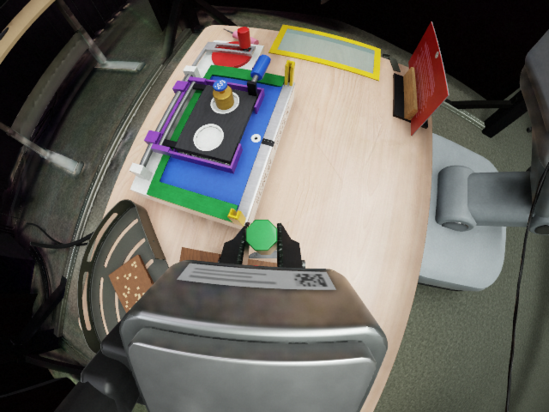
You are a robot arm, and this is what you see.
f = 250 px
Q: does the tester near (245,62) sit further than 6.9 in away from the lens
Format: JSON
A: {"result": true}
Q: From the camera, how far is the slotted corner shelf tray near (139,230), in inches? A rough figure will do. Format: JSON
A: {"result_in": 15}
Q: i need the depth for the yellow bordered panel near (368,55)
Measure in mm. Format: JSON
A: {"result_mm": 485}
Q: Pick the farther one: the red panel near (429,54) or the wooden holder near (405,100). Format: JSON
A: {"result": "wooden holder"}
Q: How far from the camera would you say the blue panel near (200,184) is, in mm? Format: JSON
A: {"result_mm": 351}
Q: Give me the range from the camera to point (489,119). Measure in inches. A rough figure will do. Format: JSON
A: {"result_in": 40}
